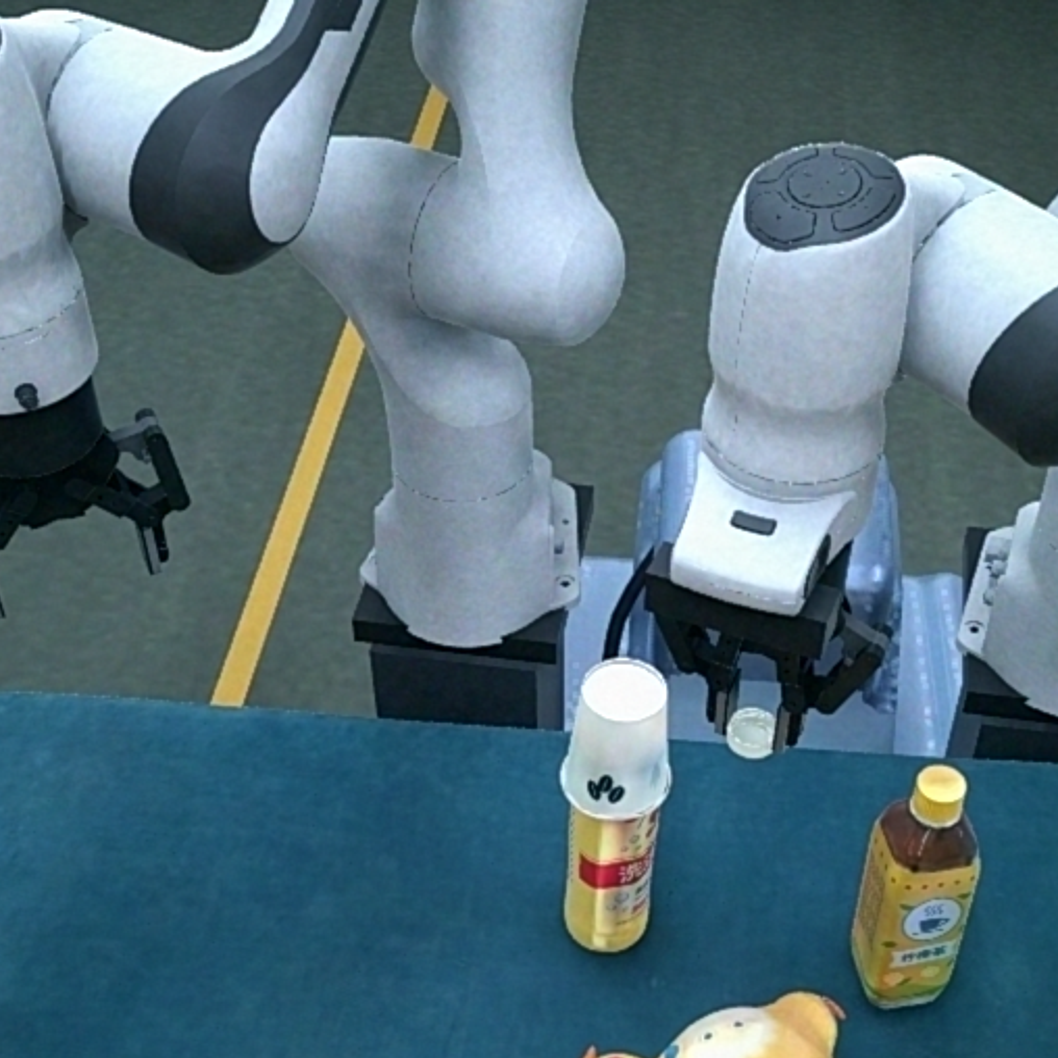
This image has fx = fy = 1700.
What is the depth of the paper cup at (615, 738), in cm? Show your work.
True span: about 10.2 cm
Edges: (615, 660), (615, 820)
Apparent span = 820 - 660 = 160 px
Depth = focal length * true span / apparent span = 1700 * 10.2 / 160 = 108.4 cm
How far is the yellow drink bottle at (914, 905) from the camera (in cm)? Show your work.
True span: about 7.4 cm
Edges: (860, 895), (965, 916)
Apparent span = sqrt((965 - 860)^2 + (916 - 895)^2) = 107 px
Depth = focal length * true span / apparent span = 1700 * 7.4 / 107 = 117.6 cm
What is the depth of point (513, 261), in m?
1.126
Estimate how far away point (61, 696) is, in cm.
136.5
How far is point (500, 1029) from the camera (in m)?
1.152
